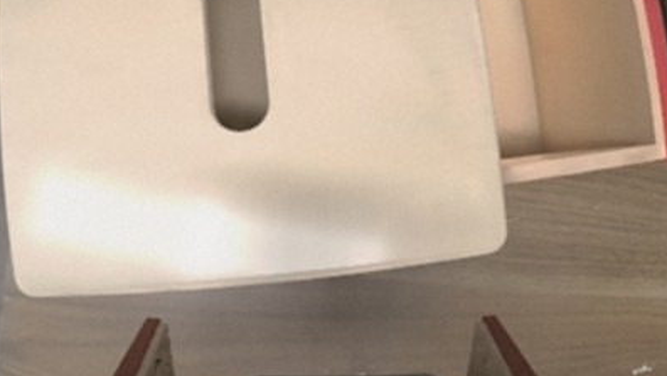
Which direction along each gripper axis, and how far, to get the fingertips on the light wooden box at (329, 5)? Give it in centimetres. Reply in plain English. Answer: The fingertips will meet the light wooden box at (329, 5) after a gripper-frame move of 0.3 cm to the right, 8.5 cm up and 4.9 cm forward.
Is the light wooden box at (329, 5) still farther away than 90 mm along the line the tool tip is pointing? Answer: No.
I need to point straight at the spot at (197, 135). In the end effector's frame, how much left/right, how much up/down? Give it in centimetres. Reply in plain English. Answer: To center the spot at (197, 135) on the tool axis, the gripper moves 3.4 cm to the left and 5.0 cm up.
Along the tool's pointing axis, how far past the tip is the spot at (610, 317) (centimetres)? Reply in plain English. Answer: To be level with the spot at (610, 317), the gripper must still advance 12.3 cm.
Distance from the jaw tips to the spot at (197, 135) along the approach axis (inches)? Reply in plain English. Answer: The forward distance from the fingertips along the tool axis to the spot at (197, 135) is 1.4 in.
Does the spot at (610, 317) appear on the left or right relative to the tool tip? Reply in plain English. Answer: With the gripper as reference, the spot at (610, 317) sits to the right.
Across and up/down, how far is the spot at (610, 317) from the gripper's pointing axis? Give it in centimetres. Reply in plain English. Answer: The alignment correction needed for the spot at (610, 317) in the gripper frame is 16.6 cm to the right and 7.7 cm down.
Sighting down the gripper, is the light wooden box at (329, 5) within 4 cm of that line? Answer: No.
